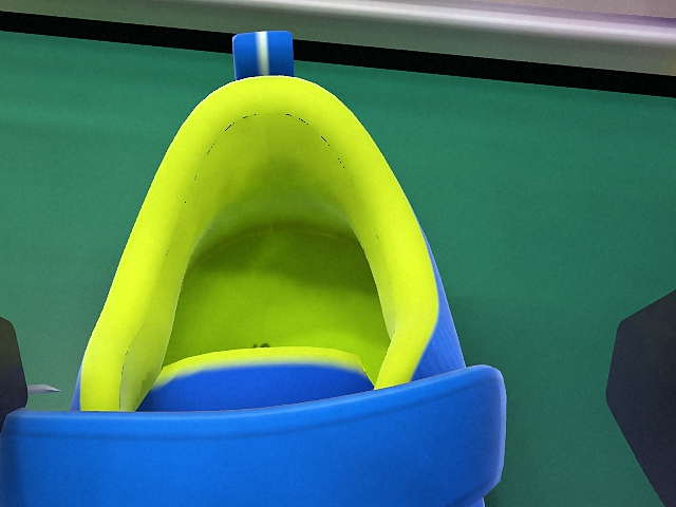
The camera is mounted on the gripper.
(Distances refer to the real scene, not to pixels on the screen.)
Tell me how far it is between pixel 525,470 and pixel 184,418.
10.0 cm
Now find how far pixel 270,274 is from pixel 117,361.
6.0 cm
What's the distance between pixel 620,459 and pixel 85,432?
11.8 cm
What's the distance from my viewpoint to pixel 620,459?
15.5 cm
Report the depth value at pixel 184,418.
7.3 cm
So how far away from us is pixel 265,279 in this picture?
15.4 cm
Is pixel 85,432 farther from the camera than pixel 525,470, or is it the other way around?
Pixel 525,470
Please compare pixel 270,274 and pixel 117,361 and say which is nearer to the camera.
Pixel 117,361
